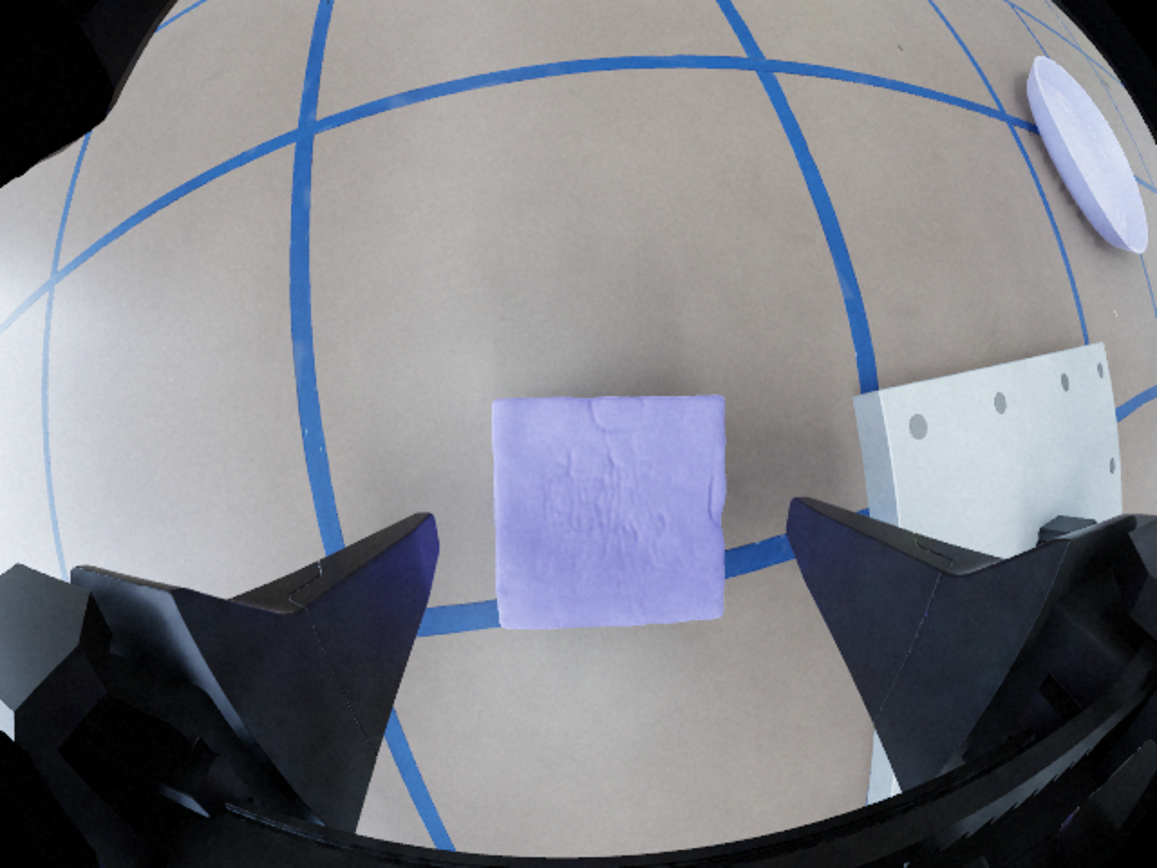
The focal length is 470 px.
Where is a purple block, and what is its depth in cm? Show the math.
Position in the image: (579, 532)
Edges: (608, 396), (610, 625)
Apparent size = sqrt((610 - 608)^2 + (625 - 396)^2) = 229 px
Physical size: about 5.9 cm
Distance = focal length * physical size / apparent size = 470 * 5.9 / 229 = 12.1 cm
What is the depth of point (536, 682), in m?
0.17
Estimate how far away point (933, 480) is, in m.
0.16
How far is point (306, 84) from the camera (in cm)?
17.7
